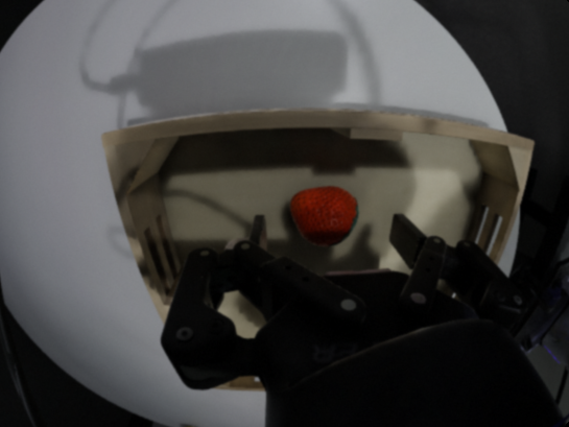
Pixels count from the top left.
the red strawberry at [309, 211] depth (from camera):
15.1 centimeters.
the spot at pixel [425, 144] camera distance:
16.7 centimeters.
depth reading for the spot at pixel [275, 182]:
17.7 centimeters.
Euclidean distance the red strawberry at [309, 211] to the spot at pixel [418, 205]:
10.6 centimeters.
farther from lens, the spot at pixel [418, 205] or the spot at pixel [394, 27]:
The spot at pixel [418, 205].
